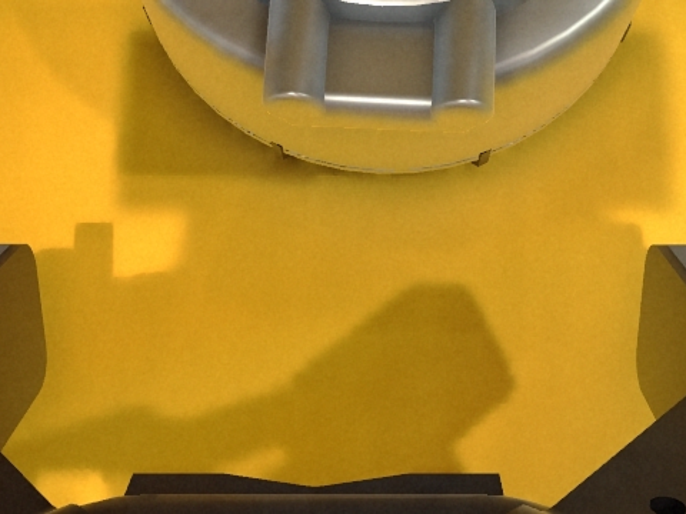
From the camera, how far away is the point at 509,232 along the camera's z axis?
18.3 centimetres

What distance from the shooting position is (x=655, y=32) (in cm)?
19.2

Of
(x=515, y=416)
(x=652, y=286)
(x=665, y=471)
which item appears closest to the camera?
(x=665, y=471)

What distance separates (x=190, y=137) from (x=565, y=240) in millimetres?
70

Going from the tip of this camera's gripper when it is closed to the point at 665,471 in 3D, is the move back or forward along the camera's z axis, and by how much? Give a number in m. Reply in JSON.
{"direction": "back", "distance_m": 0.078}

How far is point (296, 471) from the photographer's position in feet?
0.569

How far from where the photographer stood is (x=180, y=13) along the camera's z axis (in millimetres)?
155

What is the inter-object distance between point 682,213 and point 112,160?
10.3cm

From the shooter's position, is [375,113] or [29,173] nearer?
[375,113]

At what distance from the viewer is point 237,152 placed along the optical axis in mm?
188

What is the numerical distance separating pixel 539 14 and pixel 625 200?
46mm

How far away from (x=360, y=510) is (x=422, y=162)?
0.104 meters

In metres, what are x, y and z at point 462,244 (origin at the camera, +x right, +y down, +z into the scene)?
(0.021, -0.002, 0.182)

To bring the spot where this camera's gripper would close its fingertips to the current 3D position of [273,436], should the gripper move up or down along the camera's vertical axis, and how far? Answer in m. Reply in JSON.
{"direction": "down", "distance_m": 0.025}

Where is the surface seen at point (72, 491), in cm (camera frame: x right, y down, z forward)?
(-4.5, 3.9, 17.4)

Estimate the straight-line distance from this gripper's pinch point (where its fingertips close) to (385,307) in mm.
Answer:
29

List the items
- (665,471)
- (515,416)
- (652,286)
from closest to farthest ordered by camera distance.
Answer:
(665,471), (652,286), (515,416)

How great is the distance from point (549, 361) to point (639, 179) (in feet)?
0.124

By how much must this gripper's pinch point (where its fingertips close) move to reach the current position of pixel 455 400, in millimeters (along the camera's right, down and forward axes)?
(19, 19, 24)

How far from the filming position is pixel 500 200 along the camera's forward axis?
0.184 metres

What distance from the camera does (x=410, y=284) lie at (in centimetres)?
18.1

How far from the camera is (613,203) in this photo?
183mm

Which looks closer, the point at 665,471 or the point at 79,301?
the point at 665,471

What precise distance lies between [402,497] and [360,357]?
9.6cm

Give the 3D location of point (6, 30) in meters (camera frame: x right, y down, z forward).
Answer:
(-0.063, -0.043, 0.196)

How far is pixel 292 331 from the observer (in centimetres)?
17.9

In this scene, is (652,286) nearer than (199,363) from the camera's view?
Yes
